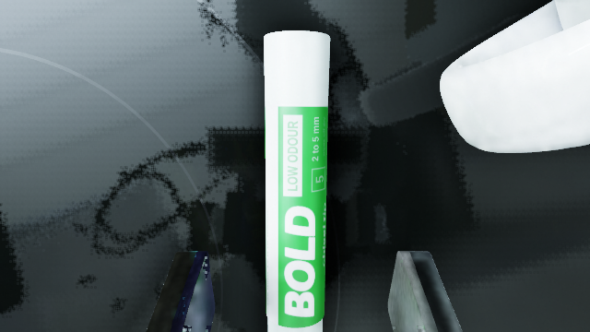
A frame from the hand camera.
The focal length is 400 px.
Estimate the camera's range to the green marker seen at <304, 93>.
A. 37.7 cm B. 19.8 cm C. 10.4 cm D. 5.5 cm
C.
What's the depth to the spot at <367, 103>?
A. 12.3 cm B. 35.8 cm C. 21.0 cm
A.
Work out how far the spot at <393, 240> is from the camera's viewpoint.
A. 6.0 cm B. 12.9 cm C. 28.0 cm D. 2.8 cm
B.
Answer this for the image: the spot at <276, 60> closer to the camera than the spot at <470, 175>?
A. No B. Yes
B.
Compute the norm of the vector from the green marker seen at <304, 93> to the spot at <398, 81>.
A. 1.6 cm B. 3.5 cm
B.
I'm wondering how far the spot at <500, 254> is from the spot at <94, 224>.
A. 6.4 cm B. 56.7 cm C. 27.4 cm D. 13.3 cm
D.
the depth at the spot at <500, 254>?
A. 19.6 cm B. 13.0 cm C. 44.4 cm D. 29.5 cm
B.
Give the depth of the spot at <94, 224> relative to the camera.
A. 12.9 cm B. 18.7 cm C. 27.2 cm
A.
